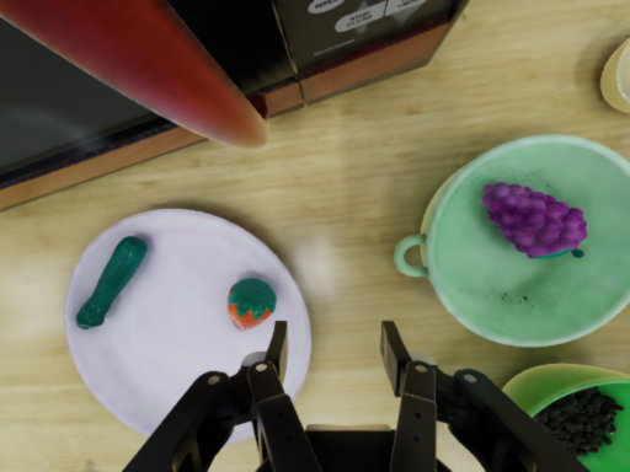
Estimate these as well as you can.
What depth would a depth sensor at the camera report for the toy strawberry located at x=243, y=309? Approx. 0.230 m
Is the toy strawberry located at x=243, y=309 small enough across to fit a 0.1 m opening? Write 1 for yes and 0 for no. 1
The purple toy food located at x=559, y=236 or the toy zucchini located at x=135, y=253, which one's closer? The purple toy food
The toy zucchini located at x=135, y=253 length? Approx. 0.108 m
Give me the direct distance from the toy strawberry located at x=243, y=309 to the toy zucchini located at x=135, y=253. Approx. 0.117 m
